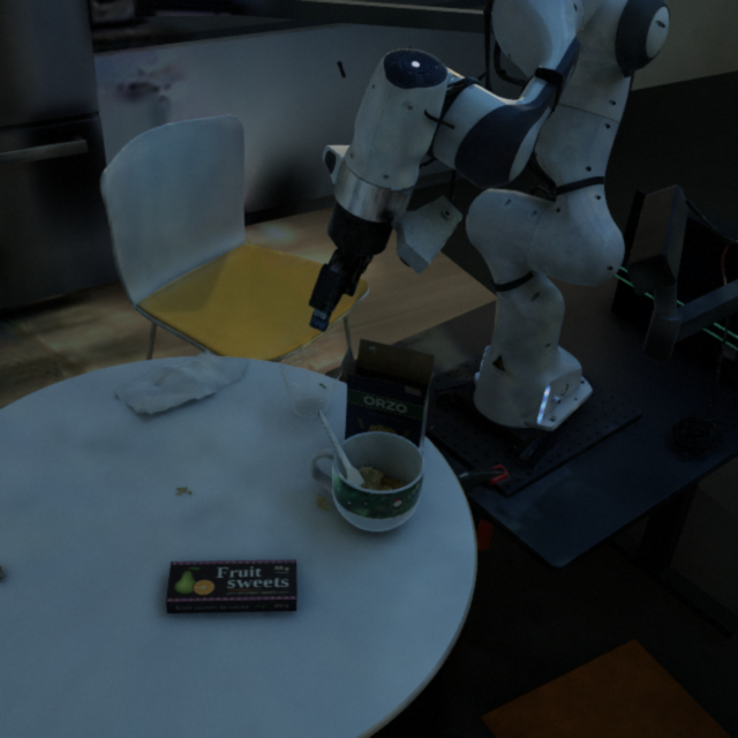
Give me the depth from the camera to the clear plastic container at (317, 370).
Around 4.9 ft.
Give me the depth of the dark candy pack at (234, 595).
Around 3.8 ft.
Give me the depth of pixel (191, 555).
Around 4.0 ft.
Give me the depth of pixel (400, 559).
Around 4.1 ft.
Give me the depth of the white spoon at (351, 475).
Around 4.3 ft.
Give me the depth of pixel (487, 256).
Around 5.1 ft.
